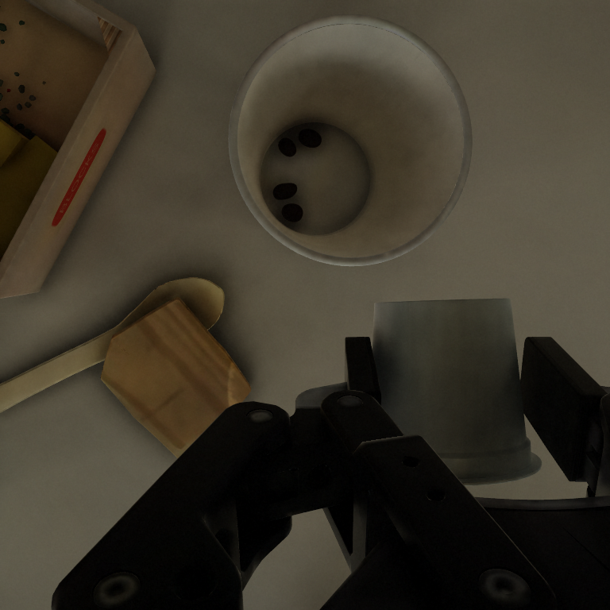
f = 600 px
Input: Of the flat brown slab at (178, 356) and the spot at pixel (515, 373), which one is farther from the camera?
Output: The flat brown slab at (178, 356)
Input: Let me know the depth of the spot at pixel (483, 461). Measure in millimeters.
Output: 146 millimeters
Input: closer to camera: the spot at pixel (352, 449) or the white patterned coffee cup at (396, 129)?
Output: The spot at pixel (352, 449)
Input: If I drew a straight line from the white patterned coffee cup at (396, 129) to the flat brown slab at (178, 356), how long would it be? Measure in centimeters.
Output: 15.7 centimeters
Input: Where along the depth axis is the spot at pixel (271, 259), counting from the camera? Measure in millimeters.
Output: 328 millimeters
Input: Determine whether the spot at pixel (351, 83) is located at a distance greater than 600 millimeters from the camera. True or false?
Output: False
